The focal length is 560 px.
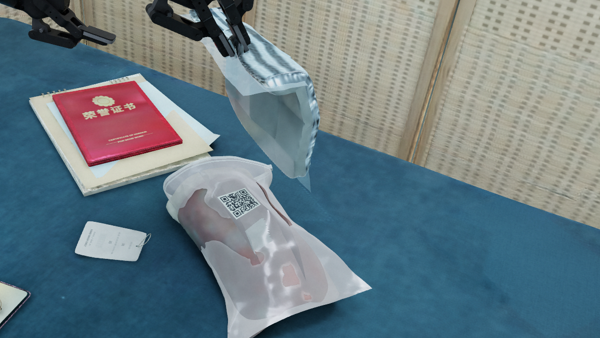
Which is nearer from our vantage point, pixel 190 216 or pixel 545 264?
pixel 190 216

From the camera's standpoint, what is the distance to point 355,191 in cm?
92.7

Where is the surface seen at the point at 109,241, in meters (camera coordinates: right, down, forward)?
(-0.259, 0.099, 0.756)

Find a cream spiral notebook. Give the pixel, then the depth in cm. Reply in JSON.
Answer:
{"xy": [129, 167], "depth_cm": 87.7}

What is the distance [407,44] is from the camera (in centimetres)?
124.3

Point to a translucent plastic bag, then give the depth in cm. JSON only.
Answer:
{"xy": [250, 294], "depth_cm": 66.8}

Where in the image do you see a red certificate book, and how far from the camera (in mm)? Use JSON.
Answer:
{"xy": [98, 132], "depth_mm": 926}

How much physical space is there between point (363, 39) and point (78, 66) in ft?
2.045

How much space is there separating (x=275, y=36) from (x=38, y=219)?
78.7 cm

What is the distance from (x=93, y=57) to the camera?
1.176 m

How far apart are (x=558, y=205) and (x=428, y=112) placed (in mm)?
356

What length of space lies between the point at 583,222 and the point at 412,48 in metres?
0.538

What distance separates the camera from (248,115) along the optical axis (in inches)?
28.78

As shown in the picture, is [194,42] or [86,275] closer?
[86,275]

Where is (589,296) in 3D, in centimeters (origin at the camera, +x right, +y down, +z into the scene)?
(41.9, 18.4, 80.1)

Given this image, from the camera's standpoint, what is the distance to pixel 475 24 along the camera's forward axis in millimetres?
1161

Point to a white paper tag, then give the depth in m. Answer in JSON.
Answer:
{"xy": [119, 238], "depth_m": 0.764}

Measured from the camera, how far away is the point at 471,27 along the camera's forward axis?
116.8cm

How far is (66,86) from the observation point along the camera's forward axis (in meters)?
1.068

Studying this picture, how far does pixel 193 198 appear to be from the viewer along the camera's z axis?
74.0 cm

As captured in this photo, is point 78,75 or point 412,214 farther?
point 78,75
